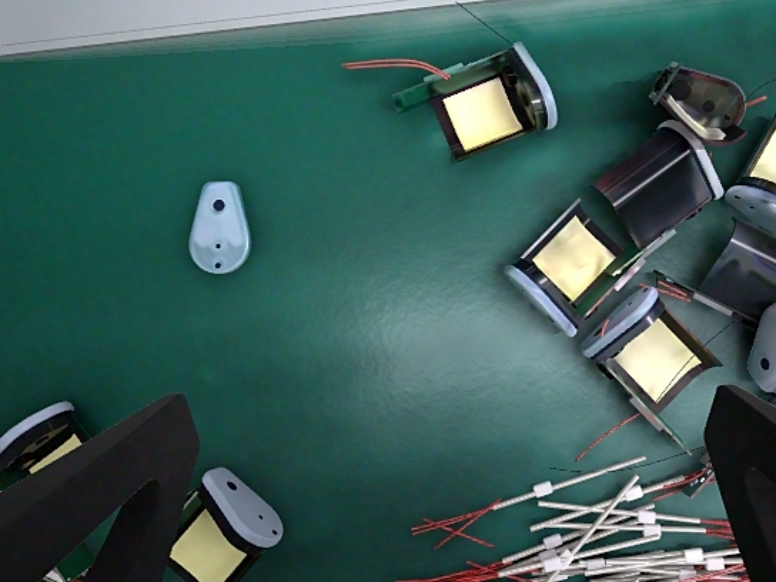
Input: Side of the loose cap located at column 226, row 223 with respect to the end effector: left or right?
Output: left
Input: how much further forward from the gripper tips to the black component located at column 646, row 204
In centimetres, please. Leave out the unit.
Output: 11.0
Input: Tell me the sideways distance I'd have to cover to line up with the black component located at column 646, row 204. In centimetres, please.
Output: right by 7.3
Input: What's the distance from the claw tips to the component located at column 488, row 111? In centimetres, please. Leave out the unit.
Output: 14.7
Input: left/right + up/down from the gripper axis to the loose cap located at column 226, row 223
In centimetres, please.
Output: left by 8.6, down by 1.7
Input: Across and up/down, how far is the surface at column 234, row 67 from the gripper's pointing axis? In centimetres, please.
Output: left by 8.6, up by 3.4
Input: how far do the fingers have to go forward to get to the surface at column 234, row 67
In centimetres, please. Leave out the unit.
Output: 15.8
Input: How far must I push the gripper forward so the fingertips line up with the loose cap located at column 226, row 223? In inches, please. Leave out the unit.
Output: 4.7
